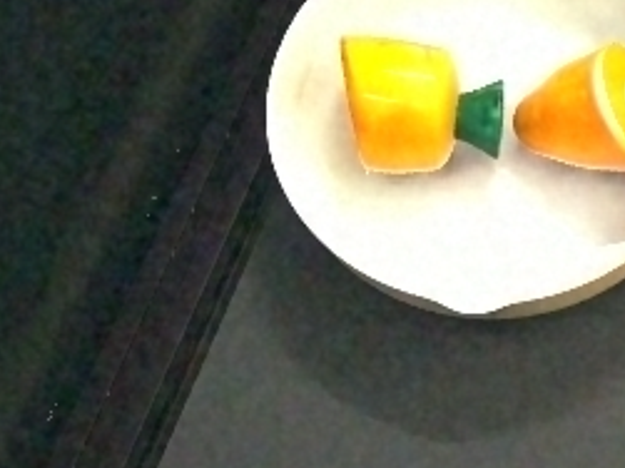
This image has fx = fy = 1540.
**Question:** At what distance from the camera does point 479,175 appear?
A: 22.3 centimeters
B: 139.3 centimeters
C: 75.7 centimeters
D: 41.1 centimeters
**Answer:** D

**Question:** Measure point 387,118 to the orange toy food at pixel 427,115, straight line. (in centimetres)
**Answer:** 1.0 centimeters.

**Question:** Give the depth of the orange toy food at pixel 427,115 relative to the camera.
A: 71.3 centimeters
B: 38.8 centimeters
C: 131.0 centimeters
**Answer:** B

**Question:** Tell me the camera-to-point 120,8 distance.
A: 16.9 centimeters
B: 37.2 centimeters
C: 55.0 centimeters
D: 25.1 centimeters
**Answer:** B

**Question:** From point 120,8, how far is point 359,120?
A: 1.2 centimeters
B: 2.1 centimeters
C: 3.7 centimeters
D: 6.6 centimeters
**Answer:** D

